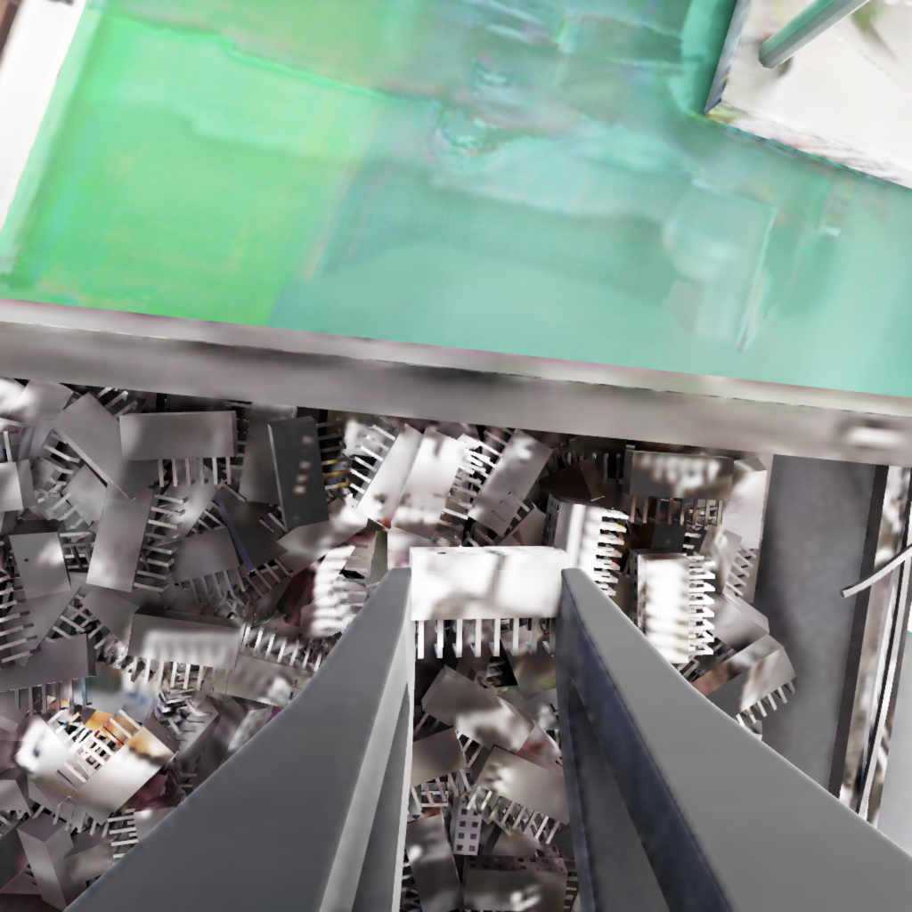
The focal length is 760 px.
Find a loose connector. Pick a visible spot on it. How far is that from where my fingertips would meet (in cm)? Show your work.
Where the fingertips would meet: at (484, 600), depth ≈ 10.5 cm
Loose connector: at (534, 580), depth ≈ 9.9 cm
Ahead = object depth - fingertip depth = 9.9 - 10.5 = -0.6 cm
Right of the fingertips ≈ 0.6 cm
Down from the fingertips ≈ -0.4 cm
Total distance = √(ahead² + right² + down²) = √((-0.6)² + 0.6² + (-0.4)²) = 0.9 cm
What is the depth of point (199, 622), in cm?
14.8
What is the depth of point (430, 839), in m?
0.15
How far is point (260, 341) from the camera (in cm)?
7.3
